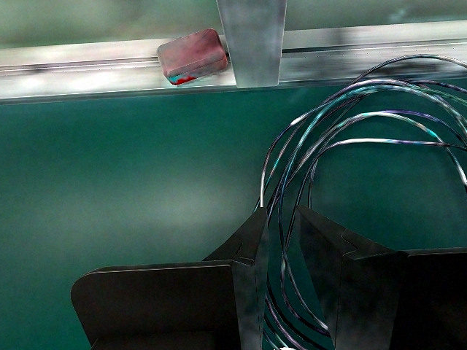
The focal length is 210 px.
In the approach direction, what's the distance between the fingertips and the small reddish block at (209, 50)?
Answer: Along the tool axis, the small reddish block at (209, 50) sits beyond the tool tip by 5.1 centimetres.
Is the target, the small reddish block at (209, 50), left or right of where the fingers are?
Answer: To bring the tool in line with the small reddish block at (209, 50), nudge it left.
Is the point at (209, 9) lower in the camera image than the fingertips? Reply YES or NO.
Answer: NO.
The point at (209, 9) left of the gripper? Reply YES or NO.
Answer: YES
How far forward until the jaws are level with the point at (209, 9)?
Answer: The forward offset of the point at (209, 9) from the gripper's fingertips along the gripper's axis is 11.0 centimetres.
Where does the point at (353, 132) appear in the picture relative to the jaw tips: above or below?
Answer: The point at (353, 132) appears above the jaw tips in the picture.
